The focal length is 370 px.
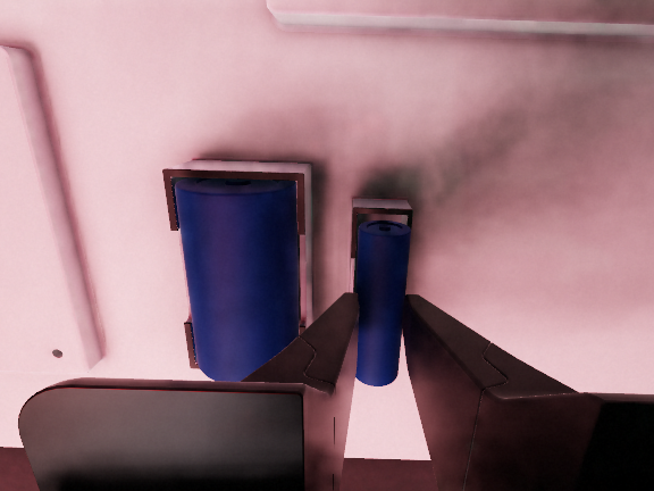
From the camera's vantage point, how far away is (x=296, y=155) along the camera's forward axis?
0.390ft

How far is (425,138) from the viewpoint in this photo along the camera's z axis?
0.114 meters

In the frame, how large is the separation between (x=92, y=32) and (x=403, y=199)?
105mm

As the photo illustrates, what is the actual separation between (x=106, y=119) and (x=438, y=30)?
104 mm

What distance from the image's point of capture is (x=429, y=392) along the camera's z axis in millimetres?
81

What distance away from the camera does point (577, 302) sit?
0.131 meters

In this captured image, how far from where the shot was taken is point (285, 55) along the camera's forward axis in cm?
10.9

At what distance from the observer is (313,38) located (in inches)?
4.22

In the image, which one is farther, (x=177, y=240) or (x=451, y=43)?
(x=177, y=240)

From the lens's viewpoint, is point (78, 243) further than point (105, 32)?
Yes

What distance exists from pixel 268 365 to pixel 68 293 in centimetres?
10.4

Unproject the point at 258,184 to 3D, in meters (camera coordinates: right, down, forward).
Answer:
(-0.019, -0.017, 0.105)

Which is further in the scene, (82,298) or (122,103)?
(82,298)

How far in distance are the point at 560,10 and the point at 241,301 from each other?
0.110 m

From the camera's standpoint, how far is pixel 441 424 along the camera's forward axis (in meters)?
0.075

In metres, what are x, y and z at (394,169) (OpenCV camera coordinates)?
(0.022, -0.024, 0.118)

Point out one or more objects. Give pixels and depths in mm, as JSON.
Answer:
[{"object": "thin blue rod", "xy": [392, 240], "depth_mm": 96}]

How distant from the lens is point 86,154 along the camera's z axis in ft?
0.404
